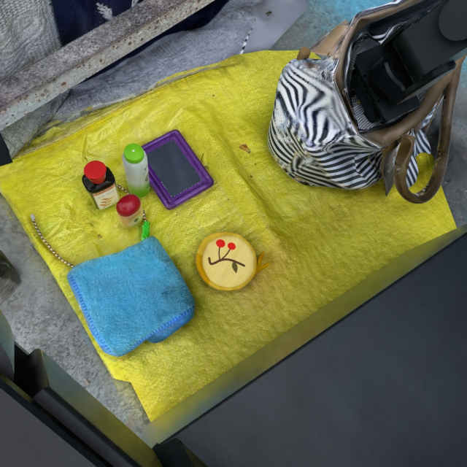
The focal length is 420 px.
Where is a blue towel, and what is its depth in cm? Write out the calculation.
Position in the image: (139, 297)
Opposite edges: (84, 318), (181, 275)
Apparent size = √((181 − 84)² + (318 − 275)²) = 106 px
Actual size ≈ 14.4 cm
Distance = focal length × actual size / apparent size = 420 × 14.4 / 106 = 57.1 cm
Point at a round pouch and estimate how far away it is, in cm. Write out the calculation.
Position in the image: (233, 254)
Opposite edges: (207, 236), (248, 282)
Apparent size = √((248 − 207)² + (282 − 236)²) = 62 px
Actual size ≈ 9.6 cm
Distance = focal length × actual size / apparent size = 420 × 9.6 / 62 = 65.0 cm
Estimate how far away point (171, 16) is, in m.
0.62
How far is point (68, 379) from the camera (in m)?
0.23
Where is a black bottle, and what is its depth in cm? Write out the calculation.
Position in the image: (111, 196)
Opposite edges: (88, 194), (115, 181)
Apparent size = √((115 − 88)² + (194 − 181)²) = 30 px
Actual size ≈ 4.2 cm
Distance = focal length × actual size / apparent size = 420 × 4.2 / 30 = 58.8 cm
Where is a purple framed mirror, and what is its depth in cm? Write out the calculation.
Position in the image: (174, 187)
Opposite edges: (156, 138), (191, 198)
Apparent size = √((191 − 156)² + (198 − 138)²) = 69 px
Actual size ≈ 11.9 cm
Distance = focal length × actual size / apparent size = 420 × 11.9 / 69 = 72.4 cm
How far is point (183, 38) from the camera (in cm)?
76.2
